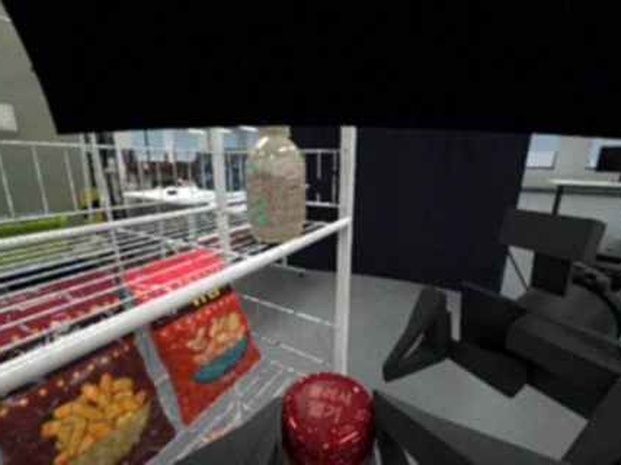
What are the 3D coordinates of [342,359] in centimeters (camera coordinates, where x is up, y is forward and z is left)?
(-20.0, 43.6, -4.9)

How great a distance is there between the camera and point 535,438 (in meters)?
1.00

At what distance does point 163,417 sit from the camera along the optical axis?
352 millimetres

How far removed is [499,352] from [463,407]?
1.17 meters

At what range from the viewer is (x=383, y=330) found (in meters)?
1.61

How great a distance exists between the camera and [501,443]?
57 mm

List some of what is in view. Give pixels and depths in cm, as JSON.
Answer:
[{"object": "beige bottle", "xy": [285, 205], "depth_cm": 26.9}, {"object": "white wire rack", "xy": [47, 359], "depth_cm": 10.6}]

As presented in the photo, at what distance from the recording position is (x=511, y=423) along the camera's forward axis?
1.05 meters

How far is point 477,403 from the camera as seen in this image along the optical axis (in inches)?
44.87

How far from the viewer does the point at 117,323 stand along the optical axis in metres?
0.13

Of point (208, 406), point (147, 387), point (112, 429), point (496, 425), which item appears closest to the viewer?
point (112, 429)

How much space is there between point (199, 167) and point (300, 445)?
1.84 meters

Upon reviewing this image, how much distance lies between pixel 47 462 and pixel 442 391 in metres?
1.32

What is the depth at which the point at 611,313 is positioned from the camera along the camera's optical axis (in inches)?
7.99

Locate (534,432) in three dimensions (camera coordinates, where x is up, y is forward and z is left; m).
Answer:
(-0.725, 1.023, -0.809)

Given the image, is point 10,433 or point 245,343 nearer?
point 10,433

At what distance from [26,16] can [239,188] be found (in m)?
1.76

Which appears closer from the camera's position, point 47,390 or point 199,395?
point 47,390
